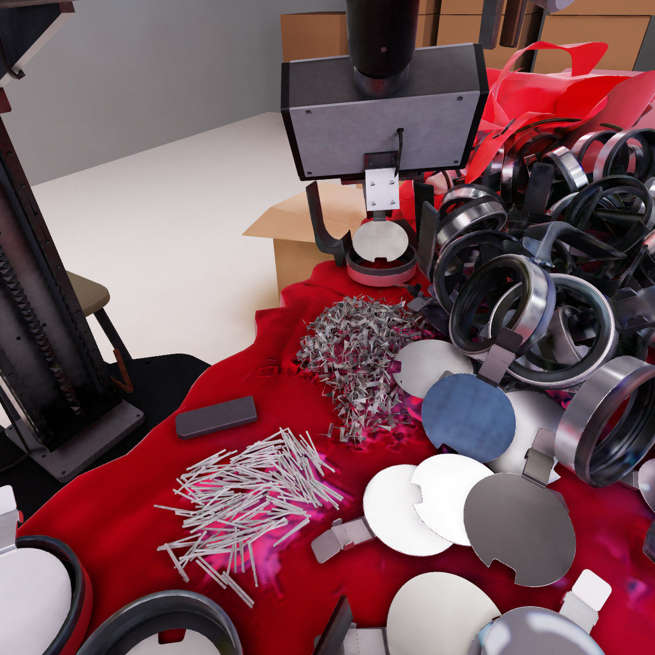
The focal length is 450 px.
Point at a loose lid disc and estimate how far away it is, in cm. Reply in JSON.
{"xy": [462, 404], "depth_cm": 27.4}
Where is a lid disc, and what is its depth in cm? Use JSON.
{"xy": [379, 231], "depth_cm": 45.9}
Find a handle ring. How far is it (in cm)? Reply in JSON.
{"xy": [536, 295], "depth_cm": 25.9}
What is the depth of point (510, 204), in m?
0.526
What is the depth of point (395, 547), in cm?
23.4
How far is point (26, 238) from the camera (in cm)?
63.5
